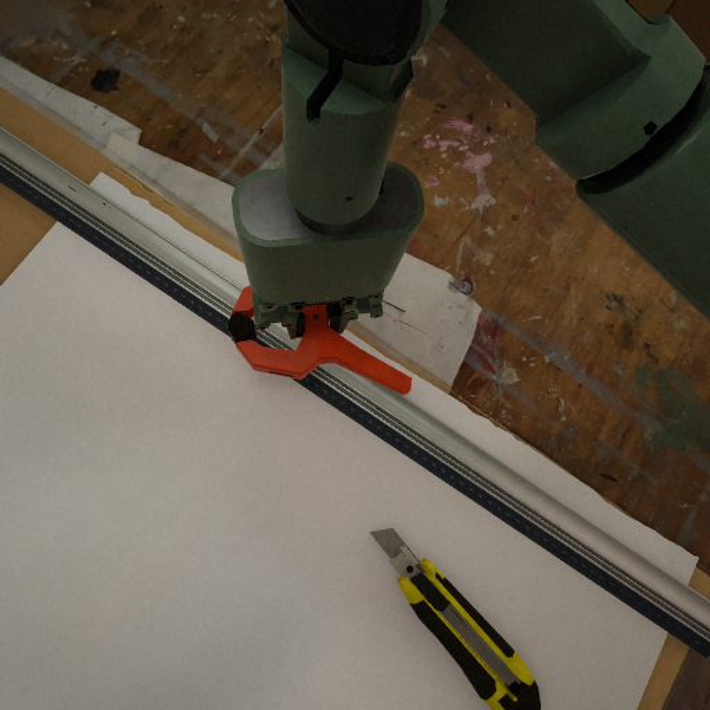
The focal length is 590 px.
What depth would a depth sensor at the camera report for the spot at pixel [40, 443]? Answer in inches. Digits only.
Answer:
19.4
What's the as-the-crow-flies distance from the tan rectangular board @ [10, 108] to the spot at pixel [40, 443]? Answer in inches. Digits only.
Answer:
12.9
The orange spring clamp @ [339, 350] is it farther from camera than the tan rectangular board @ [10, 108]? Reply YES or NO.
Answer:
NO
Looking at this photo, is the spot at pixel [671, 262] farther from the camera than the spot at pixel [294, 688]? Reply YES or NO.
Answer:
NO
